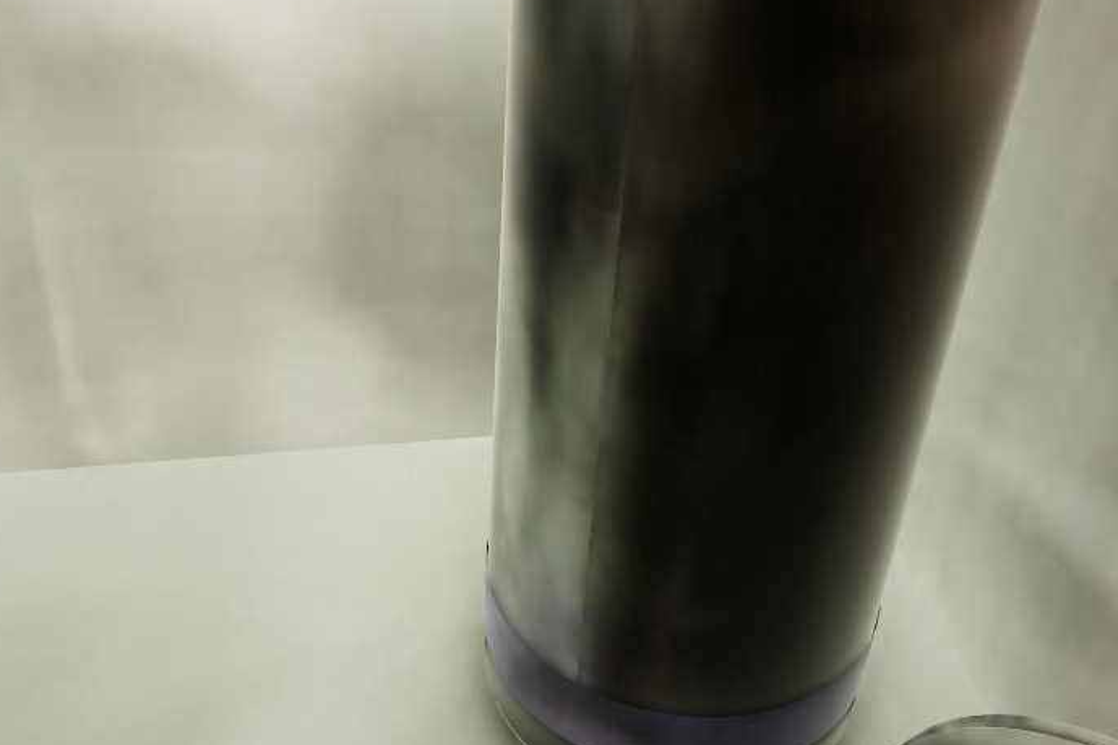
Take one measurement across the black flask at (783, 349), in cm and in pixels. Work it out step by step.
Real size ≈ 6.3 cm
Edge pixels: (496, 337), (947, 357)
Size in pixels = √((947 − 496)² + (357 − 337)²) = 451 px
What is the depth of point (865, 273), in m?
0.16
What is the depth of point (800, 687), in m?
0.20
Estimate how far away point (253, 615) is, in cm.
24.9
